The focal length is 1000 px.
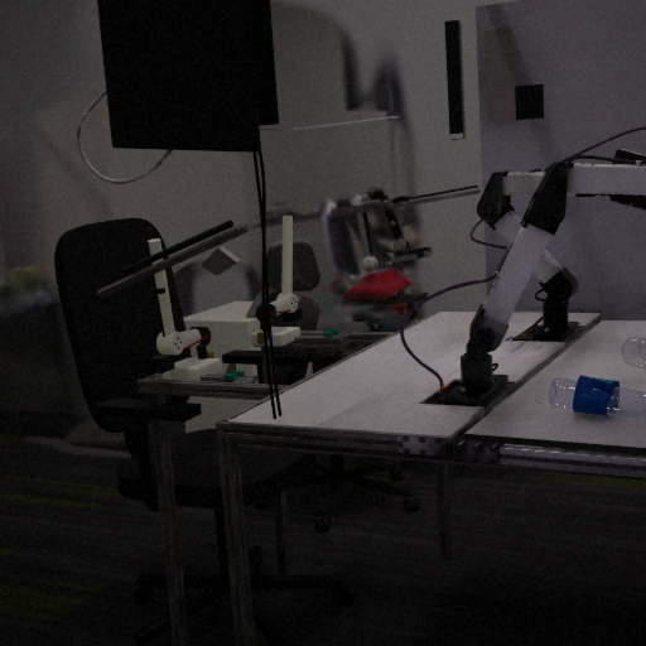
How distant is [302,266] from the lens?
12.068 ft

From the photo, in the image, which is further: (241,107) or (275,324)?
(275,324)

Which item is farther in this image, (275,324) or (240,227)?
(275,324)

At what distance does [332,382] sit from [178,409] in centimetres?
39.8

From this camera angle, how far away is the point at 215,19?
1700 millimetres

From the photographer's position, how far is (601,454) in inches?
63.31

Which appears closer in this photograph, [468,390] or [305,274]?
[468,390]

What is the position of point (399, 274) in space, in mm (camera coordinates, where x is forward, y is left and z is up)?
(3745, -287, 183)

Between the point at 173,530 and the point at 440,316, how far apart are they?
990 mm

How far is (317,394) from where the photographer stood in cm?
205.0

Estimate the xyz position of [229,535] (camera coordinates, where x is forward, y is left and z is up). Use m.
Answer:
(1.944, 0.184, -0.415)

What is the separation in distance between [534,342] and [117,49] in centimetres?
120.3

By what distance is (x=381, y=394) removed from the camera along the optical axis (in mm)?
2012

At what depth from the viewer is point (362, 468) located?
367.2 centimetres

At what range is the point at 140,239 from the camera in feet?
9.16

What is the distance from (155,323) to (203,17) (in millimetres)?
1239

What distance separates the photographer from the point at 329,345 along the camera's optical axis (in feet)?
8.84
